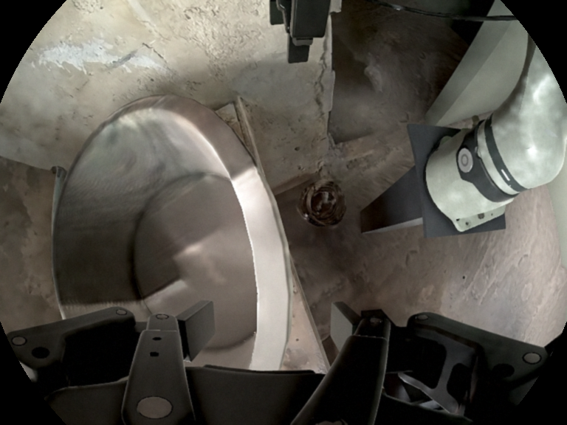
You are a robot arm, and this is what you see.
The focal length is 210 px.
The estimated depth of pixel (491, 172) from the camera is 16cm.
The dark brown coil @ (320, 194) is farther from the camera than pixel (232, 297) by 78cm.
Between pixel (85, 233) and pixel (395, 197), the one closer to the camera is pixel (85, 233).
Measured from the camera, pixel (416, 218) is 45cm away.
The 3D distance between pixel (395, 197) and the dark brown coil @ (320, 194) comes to 57cm.
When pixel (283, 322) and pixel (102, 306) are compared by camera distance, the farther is pixel (102, 306).
